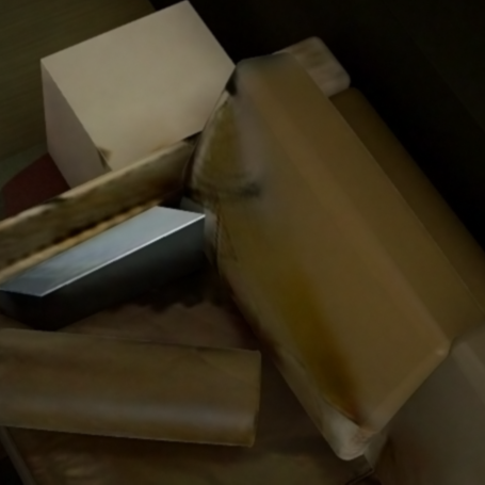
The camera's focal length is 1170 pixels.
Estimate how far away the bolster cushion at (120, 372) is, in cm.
204.2
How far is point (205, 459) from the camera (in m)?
2.117
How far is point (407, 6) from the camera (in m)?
2.080
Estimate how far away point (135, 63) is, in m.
2.602
